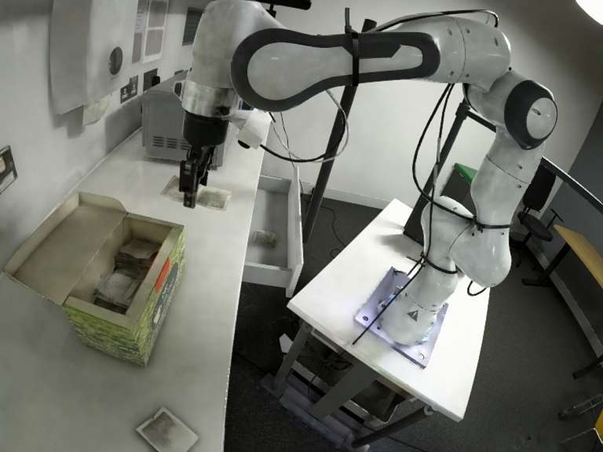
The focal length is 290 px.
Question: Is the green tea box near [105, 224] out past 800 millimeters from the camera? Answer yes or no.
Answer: No

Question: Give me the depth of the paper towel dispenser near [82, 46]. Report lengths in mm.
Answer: 440 millimeters

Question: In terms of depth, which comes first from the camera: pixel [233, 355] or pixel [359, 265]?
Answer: Pixel [359, 265]

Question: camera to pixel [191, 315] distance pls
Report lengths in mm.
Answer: 521 millimeters

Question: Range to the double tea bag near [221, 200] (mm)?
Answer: 513 millimeters

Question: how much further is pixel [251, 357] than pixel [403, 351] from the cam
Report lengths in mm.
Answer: 653 millimeters

